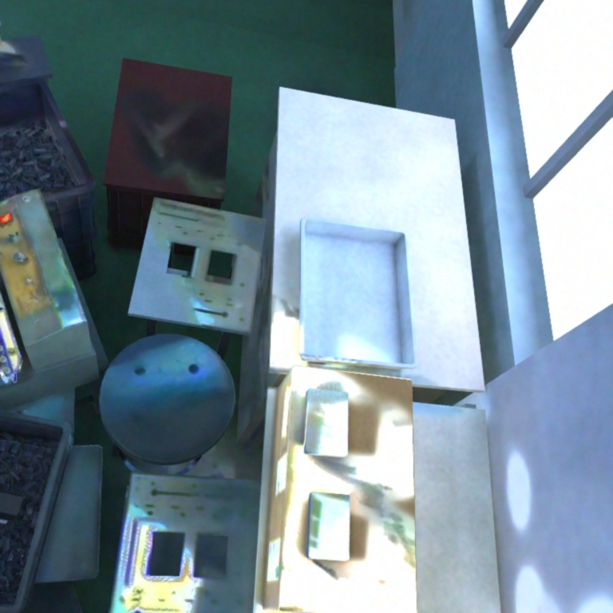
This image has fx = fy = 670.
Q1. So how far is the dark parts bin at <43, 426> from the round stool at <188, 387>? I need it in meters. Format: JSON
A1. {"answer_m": 0.35}

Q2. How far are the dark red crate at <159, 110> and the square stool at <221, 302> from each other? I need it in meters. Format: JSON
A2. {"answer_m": 0.80}

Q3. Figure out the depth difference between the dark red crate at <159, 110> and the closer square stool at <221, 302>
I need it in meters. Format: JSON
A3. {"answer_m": 0.41}

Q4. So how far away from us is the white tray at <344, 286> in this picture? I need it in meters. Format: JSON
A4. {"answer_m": 1.75}

